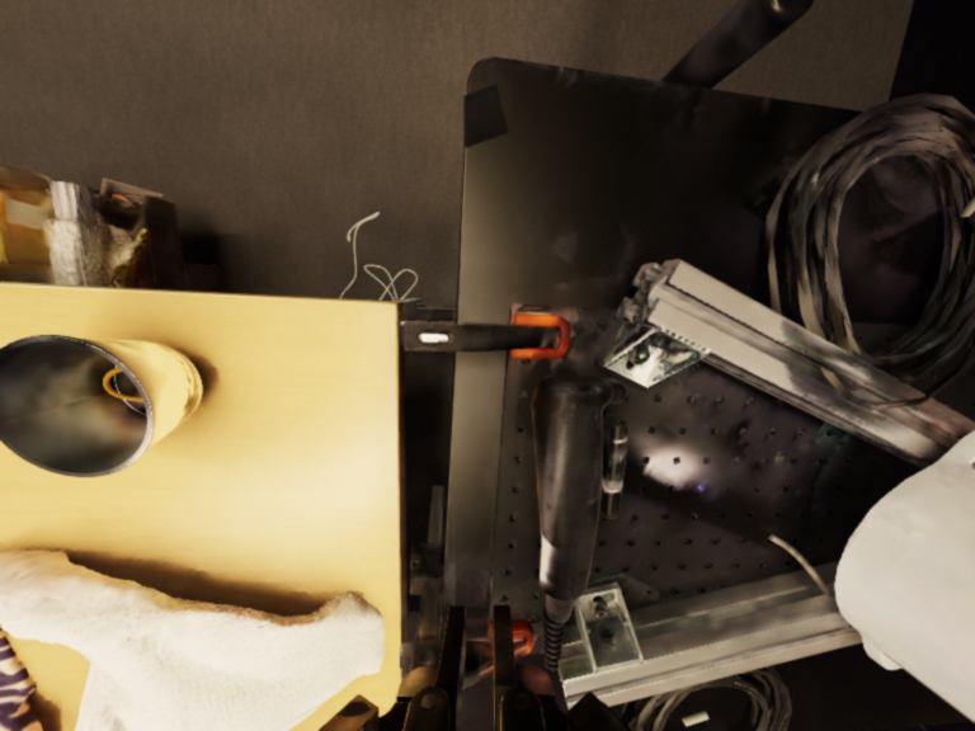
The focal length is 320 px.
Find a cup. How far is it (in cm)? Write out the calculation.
Location: (81, 442)
Edge pixels: (100, 339), (100, 475)
Span in the image = 475 − 339 = 136 px
True span ≈ 7.6 cm
Distance from the camera = focal length × true span / span in the image = 320 × 7.6 / 136 = 17.9 cm
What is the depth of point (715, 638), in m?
0.25
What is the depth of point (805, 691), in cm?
34.4
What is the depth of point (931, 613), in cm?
17.9
